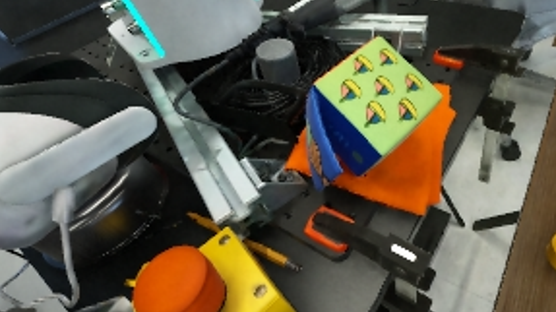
Q1. Could you estimate how far point (x=95, y=10) is from the camera? Answer in m. Tell me briefly.
A1. About 0.821 m from the camera.

Q2. How far off is the colorful toy cube at (x=390, y=111) from whoever took this picture? Answer in m. Answer in a sentence.
A2. The colorful toy cube at (x=390, y=111) sits about 0.229 m away.

Q3. How far is point (x=316, y=281) from where the picture was taken? Answer in m. Tell me briefly.
A3. 0.272 m from the camera.

